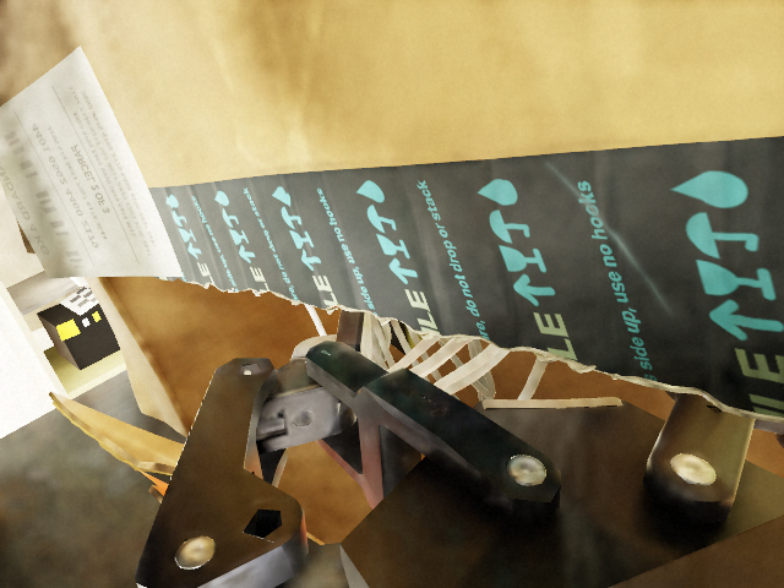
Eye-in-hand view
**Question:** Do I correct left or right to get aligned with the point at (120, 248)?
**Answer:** Left

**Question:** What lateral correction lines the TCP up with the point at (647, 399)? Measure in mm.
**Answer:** 109mm to the right

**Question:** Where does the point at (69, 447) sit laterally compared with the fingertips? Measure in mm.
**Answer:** 298mm to the left

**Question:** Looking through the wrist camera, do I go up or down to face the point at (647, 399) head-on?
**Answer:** Down

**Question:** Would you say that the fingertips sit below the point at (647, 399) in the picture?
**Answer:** No

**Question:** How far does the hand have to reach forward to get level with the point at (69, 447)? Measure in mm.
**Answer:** Roughly 132mm

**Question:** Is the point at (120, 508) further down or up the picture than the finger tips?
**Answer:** Down

